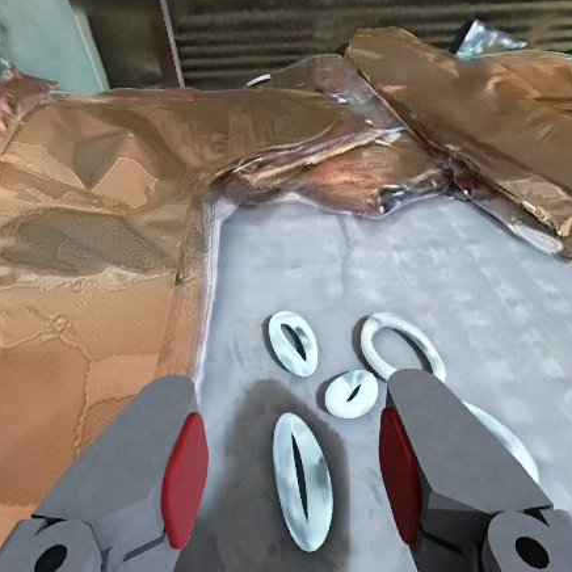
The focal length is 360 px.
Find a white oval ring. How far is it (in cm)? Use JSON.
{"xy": [314, 539], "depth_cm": 13.7}
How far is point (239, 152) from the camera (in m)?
0.301
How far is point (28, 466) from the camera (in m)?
0.158
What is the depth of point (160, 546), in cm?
9.6
